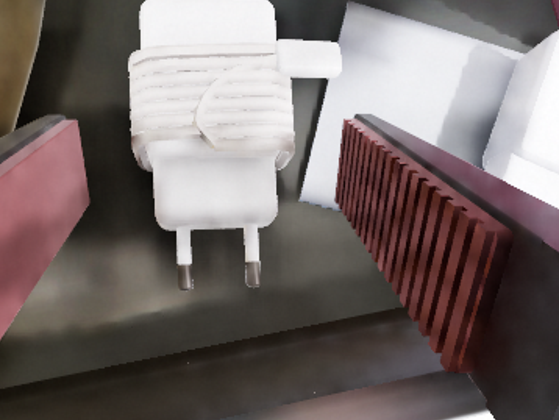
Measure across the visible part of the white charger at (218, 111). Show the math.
True size ≈ 4.4 cm
Endpoints: (129, 78), (293, 140)
Size in the image = √((293 - 129)² + (140 - 78)²) = 175 px
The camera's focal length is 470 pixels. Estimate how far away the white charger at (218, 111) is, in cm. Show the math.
Depth = focal length · true size / size in the image = 470 · 4.4 / 175 = 11.8 cm
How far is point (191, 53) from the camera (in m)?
0.12
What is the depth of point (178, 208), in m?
0.12
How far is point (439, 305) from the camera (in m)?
0.07
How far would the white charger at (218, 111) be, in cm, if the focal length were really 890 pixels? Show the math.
Depth = focal length · true size / size in the image = 890 · 4.4 / 175 = 22.4 cm
